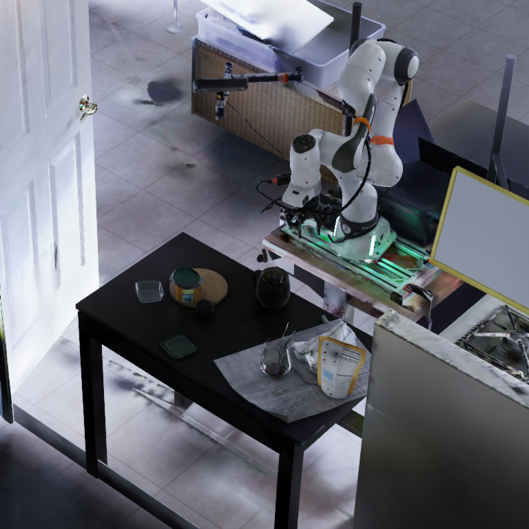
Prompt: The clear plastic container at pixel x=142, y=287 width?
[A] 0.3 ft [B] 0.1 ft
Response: [A]

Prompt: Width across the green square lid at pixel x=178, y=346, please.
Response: 0.3 ft

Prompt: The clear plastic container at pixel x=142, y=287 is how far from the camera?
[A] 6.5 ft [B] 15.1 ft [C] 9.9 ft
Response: [B]

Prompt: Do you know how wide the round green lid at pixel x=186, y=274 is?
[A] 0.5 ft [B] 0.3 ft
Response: [B]

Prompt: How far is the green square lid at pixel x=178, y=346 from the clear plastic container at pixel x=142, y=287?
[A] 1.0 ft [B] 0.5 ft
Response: [A]

